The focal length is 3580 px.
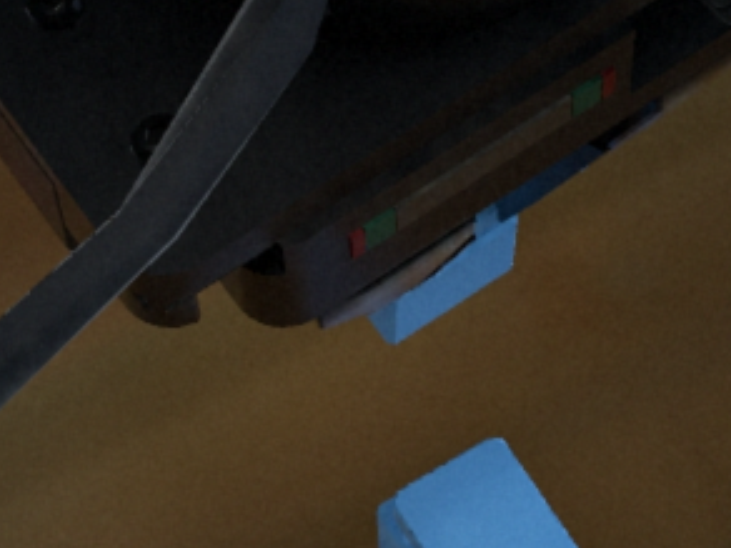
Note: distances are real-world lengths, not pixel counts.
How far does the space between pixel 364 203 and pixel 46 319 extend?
10.7cm

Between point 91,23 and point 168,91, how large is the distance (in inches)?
0.44

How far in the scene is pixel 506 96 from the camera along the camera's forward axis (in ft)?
1.19

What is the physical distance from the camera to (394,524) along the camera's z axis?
47.7 cm

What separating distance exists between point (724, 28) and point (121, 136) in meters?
0.07

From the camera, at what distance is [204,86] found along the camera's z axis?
0.25 m

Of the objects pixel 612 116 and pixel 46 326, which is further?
pixel 612 116

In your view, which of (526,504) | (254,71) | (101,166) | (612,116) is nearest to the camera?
(254,71)

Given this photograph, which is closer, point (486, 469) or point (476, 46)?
point (476, 46)

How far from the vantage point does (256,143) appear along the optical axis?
0.35m

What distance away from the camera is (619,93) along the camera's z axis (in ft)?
1.23

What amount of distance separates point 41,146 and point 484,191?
49 mm

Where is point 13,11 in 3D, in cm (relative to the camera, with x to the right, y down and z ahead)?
(-3.5, -2.6, 36.1)

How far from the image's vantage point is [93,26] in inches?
14.17

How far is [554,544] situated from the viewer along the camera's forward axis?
1.544ft

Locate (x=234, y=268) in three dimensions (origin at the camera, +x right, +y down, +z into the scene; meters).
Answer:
(-0.013, 0.000, 0.355)

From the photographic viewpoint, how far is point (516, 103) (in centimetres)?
36.2
